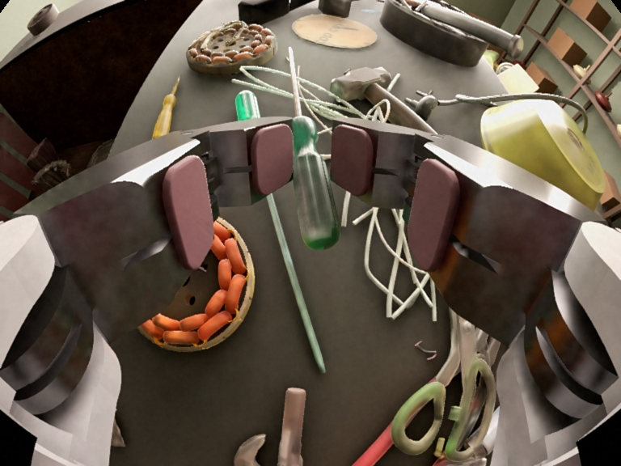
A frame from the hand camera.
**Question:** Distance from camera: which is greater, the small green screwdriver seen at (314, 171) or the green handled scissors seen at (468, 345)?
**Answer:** Probably the green handled scissors.

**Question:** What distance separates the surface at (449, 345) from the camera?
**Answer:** Approximately 7.6 inches.

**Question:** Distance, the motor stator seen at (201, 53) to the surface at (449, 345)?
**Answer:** Straight line: 17.7 inches.

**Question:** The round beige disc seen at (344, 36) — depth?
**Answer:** It's about 13.8 inches away.

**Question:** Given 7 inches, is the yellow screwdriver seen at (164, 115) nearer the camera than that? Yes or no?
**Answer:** no

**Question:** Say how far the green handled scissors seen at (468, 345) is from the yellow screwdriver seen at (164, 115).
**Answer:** They're about 14.9 inches apart.

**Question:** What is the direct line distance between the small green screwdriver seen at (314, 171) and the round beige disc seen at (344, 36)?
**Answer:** Around 14.5 inches, point to point.

